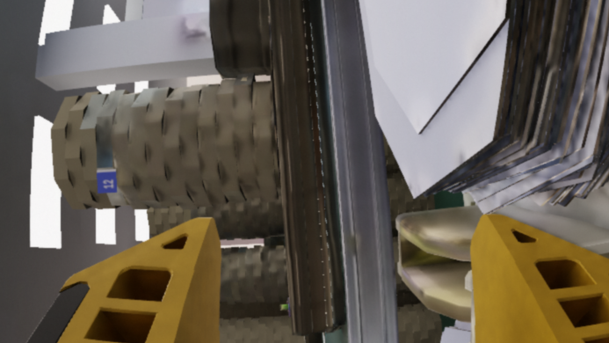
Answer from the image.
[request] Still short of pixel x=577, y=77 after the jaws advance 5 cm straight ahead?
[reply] Yes
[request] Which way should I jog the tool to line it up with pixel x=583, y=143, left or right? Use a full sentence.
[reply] To reach pixel x=583, y=143, the hand has to go right.
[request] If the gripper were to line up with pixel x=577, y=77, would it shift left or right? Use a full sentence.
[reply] To reach pixel x=577, y=77, the hand has to go right.
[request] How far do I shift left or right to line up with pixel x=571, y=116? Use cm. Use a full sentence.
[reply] The TCP must translate sideways to align with pixel x=571, y=116, by 11.6 cm right.
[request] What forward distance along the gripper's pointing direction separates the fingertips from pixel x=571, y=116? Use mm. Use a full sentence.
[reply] Only counting the approach direction, pixel x=571, y=116 is forward of the fingertip plane by 87 mm.
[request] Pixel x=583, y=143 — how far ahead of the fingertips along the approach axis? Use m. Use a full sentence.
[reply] In the gripper's forward direction, the gap from the tips to pixel x=583, y=143 measures 0.081 m.
